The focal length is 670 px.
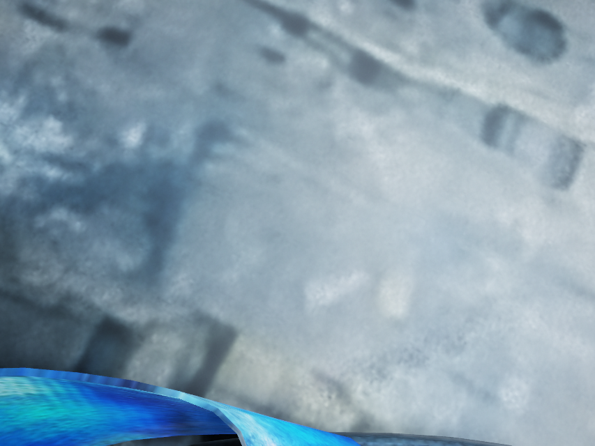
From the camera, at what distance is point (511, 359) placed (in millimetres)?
153

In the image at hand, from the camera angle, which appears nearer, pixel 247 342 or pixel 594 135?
pixel 247 342

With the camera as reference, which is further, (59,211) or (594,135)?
(594,135)

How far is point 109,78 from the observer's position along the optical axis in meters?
0.158

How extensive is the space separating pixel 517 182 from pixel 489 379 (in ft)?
0.156

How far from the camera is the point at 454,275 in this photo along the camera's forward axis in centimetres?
15.6

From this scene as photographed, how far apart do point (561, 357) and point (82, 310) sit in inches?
4.24

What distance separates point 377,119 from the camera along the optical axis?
0.538 feet

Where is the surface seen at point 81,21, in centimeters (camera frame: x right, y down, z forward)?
(-5.2, -4.9, 16.1)

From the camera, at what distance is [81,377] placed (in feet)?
0.375

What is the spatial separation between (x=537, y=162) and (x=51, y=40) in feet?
0.397

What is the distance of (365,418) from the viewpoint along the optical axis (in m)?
0.146

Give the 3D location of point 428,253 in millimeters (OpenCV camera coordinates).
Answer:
(30, 7, 157)

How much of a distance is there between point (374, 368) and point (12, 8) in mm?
120

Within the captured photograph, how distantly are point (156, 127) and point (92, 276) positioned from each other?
1.48 inches

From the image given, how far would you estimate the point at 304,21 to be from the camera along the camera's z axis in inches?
6.62

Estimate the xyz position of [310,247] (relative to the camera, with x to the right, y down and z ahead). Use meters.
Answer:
(0.003, 0.006, 0.154)

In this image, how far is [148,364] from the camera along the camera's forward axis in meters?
0.143

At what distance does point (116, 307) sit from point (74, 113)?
47mm

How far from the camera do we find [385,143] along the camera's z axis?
163 mm
